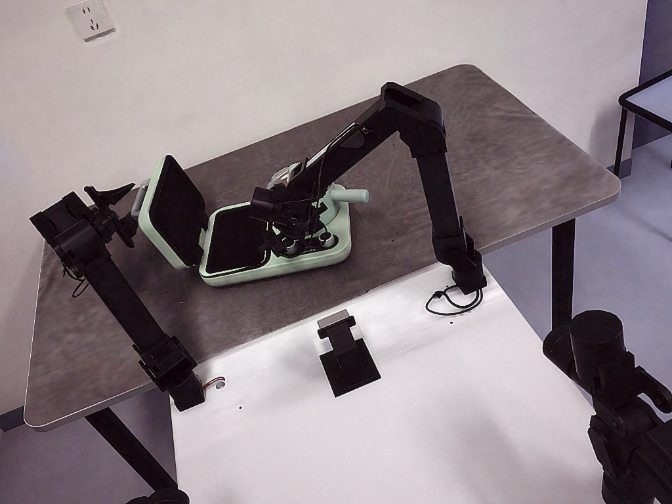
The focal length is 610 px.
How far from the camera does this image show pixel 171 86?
1.692m

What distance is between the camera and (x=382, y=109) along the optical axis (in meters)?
0.952

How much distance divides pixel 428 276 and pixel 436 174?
310 millimetres

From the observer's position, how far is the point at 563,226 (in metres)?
1.475

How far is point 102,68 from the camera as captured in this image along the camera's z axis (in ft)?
5.273

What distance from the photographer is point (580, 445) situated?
937mm

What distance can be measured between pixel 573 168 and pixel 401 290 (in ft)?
1.729

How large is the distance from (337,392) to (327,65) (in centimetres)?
105.4

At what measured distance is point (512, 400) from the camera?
102.3 centimetres

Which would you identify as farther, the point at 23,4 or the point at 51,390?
the point at 23,4

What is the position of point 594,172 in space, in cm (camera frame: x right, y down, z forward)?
(59.9, -18.3, 140.6)

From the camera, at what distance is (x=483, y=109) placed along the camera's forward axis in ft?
5.586

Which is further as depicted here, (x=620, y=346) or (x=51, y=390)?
(x=51, y=390)

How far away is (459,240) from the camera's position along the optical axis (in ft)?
3.709

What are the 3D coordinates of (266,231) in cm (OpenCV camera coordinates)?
(-14.4, -4.2, 126.4)

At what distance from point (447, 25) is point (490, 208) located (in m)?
0.728

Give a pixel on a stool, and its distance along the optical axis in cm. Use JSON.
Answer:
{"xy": [658, 107], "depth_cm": 201.3}

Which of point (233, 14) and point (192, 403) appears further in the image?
point (233, 14)
